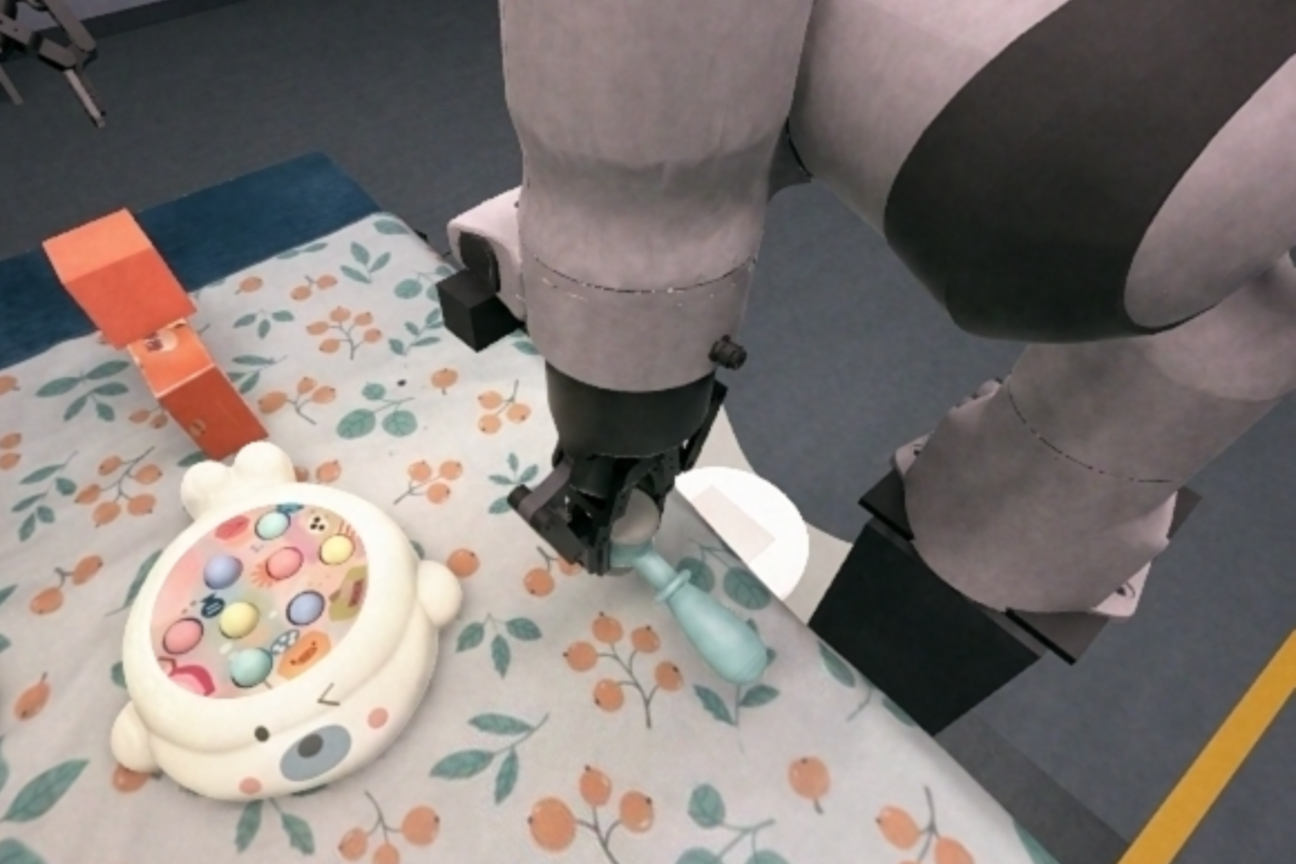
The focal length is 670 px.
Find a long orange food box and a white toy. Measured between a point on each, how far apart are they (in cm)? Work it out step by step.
Long orange food box: pixel (179, 373), depth ~ 52.0 cm
White toy: pixel (318, 637), depth ~ 42.1 cm
Gap across the image ~ 22.8 cm
Depth gap = 52.0 - 42.1 = 9.9 cm
Distance = sqrt(gap across the image**2 + depth gap**2) = sqrt(22.8**2 + 9.9**2) = 24.9 cm
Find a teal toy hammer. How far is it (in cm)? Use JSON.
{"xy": [740, 641], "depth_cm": 36.2}
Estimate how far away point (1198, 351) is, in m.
0.315
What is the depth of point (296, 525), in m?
0.473
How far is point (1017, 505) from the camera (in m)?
0.424
